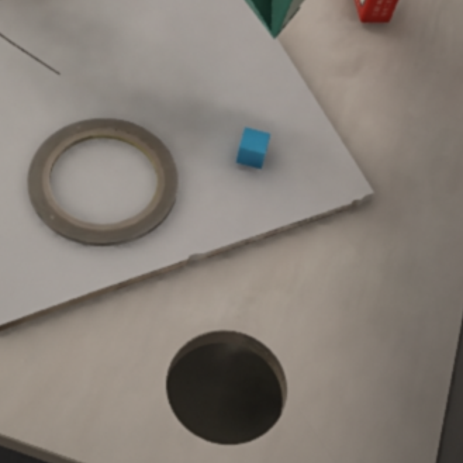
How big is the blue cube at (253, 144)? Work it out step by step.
Real size ≈ 2.7 cm
Opposite edges: (248, 165), (257, 130)
Apparent size = √((257 − 248)² + (165 − 130)²) = 36 px
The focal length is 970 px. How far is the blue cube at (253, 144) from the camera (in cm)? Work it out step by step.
Distance = focal length × real size ÷ apparent size = 970 × 2.7 ÷ 36 = 72.8 cm
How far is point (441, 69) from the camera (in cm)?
81.2
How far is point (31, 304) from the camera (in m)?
0.64
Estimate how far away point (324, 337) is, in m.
0.66
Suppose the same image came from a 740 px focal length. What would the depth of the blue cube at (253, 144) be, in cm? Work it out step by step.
Distance = focal length × real size ÷ apparent size = 740 × 2.7 ÷ 36 = 55.5 cm
